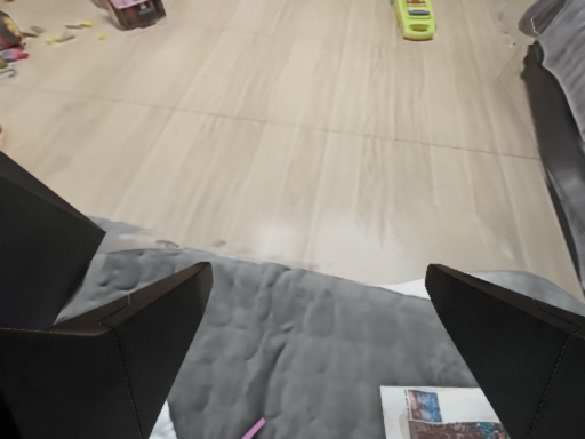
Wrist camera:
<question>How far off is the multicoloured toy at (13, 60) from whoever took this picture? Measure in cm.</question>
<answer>116.6 cm</answer>
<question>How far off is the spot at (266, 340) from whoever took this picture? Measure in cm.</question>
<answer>35.3 cm</answer>
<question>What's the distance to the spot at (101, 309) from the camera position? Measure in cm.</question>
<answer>6.6 cm</answer>
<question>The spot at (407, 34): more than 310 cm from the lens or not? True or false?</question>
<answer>False</answer>
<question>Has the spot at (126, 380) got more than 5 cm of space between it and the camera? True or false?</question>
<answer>True</answer>
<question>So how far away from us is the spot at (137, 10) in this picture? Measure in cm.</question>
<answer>122.2 cm</answer>
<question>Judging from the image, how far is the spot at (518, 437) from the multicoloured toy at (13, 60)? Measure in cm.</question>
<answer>183.1 cm</answer>
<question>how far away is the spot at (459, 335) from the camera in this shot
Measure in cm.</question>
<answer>8.8 cm</answer>
